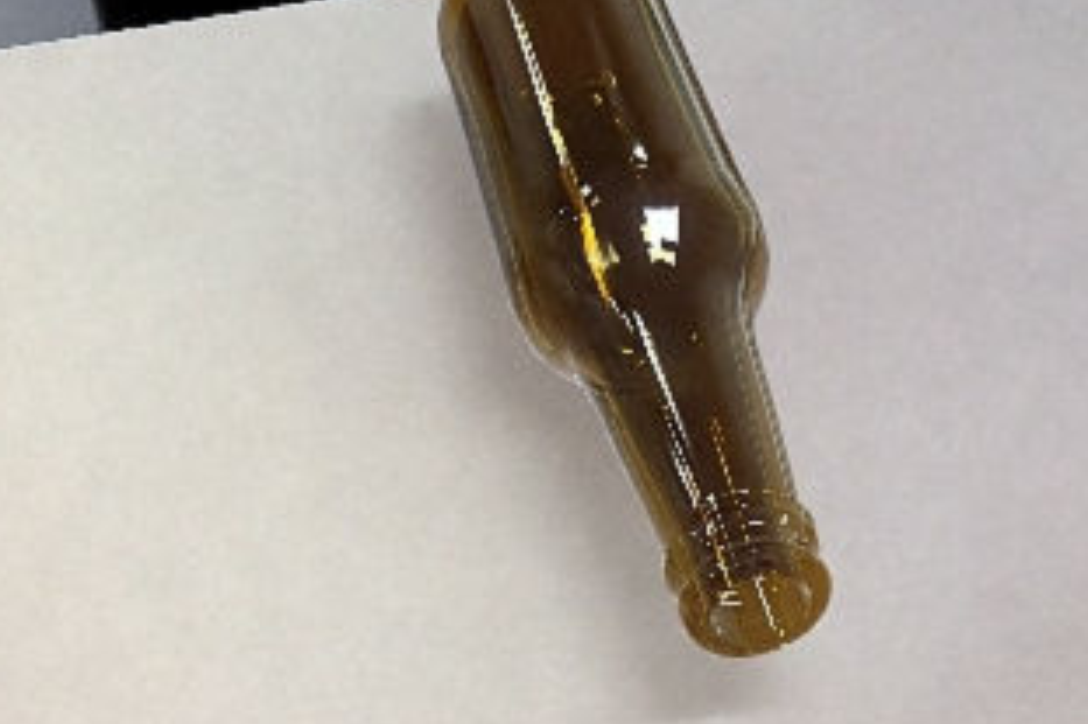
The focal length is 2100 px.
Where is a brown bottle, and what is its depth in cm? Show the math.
Position in the image: (603, 120)
Endpoints: (517, 321), (769, 253)
Size in pixels = √((769 − 517)² + (321 − 253)²) = 261 px
True size ≈ 5.1 cm
Distance from the camera = focal length × true size / size in pixels = 2100 × 5.1 / 261 = 41.0 cm
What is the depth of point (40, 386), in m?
0.428
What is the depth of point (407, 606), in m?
0.384
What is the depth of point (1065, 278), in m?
0.462
